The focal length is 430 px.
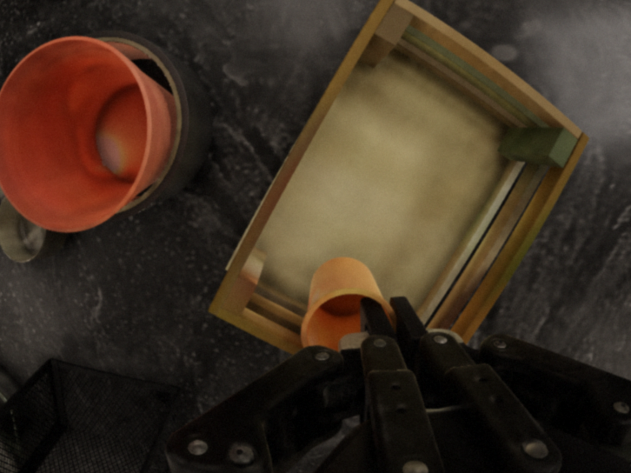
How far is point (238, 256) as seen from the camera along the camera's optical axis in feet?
0.567

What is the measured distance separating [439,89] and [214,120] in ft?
0.397

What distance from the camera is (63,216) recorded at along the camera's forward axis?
0.520 ft

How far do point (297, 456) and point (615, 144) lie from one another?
10.27 inches

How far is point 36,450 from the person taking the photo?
0.220 meters

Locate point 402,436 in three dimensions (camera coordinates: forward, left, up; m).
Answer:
(0.077, -0.018, -0.040)

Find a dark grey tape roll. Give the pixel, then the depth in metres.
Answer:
(194,91), 0.183 metres

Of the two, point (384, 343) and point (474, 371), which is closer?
point (474, 371)

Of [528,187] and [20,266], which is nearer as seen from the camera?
[528,187]

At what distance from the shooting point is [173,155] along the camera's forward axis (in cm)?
17.3

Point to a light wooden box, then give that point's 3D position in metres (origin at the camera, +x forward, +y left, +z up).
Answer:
(424, 168), at (0.222, -0.059, 0.037)

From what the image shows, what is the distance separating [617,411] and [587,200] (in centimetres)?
19.2

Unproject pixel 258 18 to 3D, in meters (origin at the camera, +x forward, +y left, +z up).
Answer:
(0.206, 0.030, 0.116)

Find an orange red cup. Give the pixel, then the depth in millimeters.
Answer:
(52, 106), 169 millimeters

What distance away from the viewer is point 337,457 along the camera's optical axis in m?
0.081

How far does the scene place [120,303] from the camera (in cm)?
24.0

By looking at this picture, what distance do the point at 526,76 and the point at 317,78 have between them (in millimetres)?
121

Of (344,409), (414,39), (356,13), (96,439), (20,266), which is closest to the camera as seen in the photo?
(344,409)

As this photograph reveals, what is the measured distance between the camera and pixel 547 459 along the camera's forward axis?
0.215 ft

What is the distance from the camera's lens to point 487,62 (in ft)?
0.515
